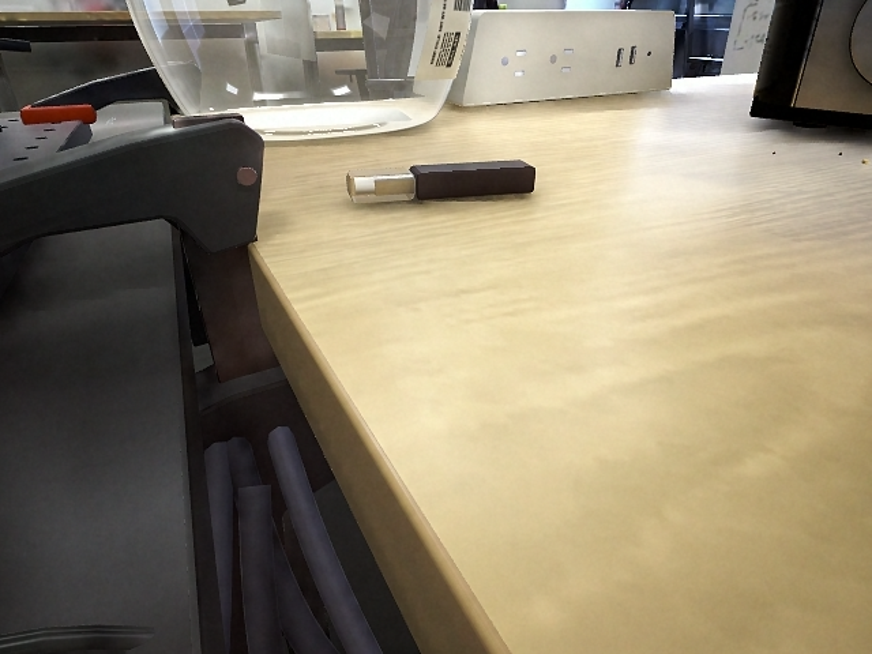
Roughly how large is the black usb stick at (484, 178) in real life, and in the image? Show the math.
Actual size ≈ 4.1 cm
Edge pixels: (415, 183), (535, 176)
Size in the image = √((535 - 415)² + (183 - 176)²) = 120 px
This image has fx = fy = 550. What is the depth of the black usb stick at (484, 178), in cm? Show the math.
Distance from the camera = focal length × actual size / size in the image = 550 × 4.1 / 120 = 18.8 cm
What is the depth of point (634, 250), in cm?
14.4
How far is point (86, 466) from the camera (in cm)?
8.9
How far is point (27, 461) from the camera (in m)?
0.090
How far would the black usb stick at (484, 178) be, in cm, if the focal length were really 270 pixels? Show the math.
Distance from the camera = focal length × actual size / size in the image = 270 × 4.1 / 120 = 9.2 cm
